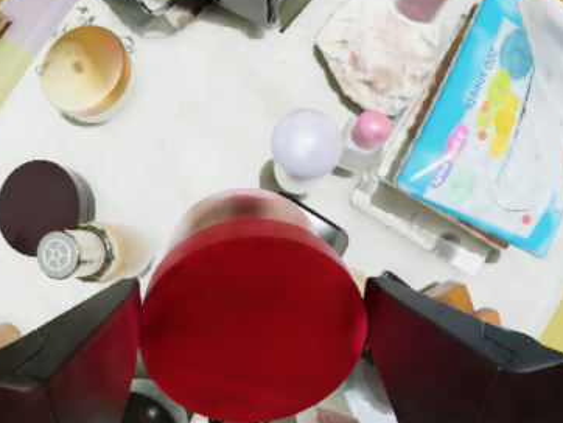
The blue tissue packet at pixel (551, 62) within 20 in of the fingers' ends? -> Yes.
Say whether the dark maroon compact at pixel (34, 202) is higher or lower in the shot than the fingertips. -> Higher.
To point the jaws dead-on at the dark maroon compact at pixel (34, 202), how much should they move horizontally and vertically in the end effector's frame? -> 0.14 m left and 0.04 m down.
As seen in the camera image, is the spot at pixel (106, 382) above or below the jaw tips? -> Below.
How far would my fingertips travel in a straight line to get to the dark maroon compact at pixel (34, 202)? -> 0.26 m.
